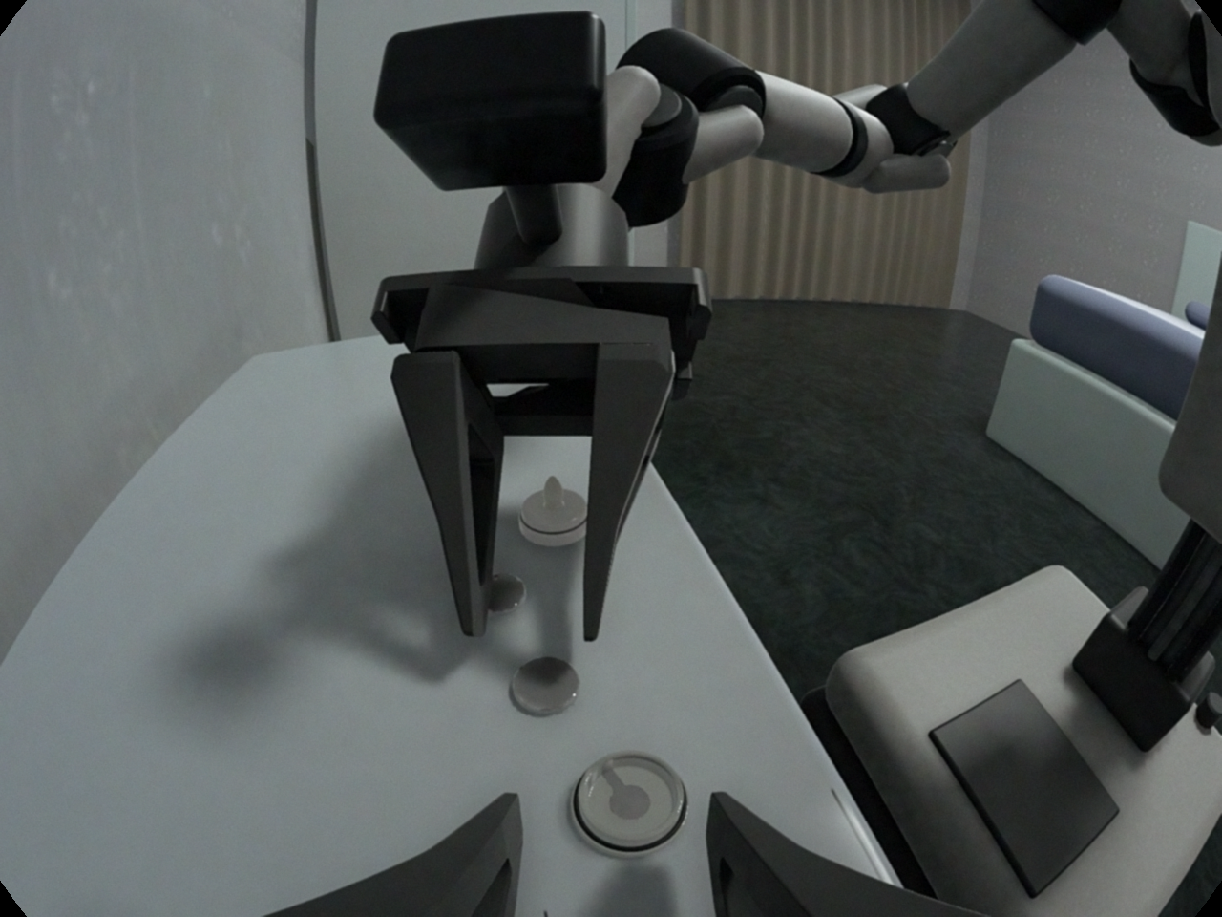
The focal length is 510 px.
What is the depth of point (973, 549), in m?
0.86
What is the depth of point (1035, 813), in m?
0.26
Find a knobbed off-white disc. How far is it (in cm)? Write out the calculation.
Position in the image: (551, 506)
Opposite edges: (530, 541), (578, 493)
Apparent size = √((578 - 530)² + (541 - 493)²) = 68 px
Physical size ≈ 2.9 cm
Distance from the camera = focal length · physical size / apparent size = 510 · 2.9 / 68 = 21.8 cm
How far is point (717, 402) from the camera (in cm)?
145.3
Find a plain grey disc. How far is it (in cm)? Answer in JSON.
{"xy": [543, 690], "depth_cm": 13.6}
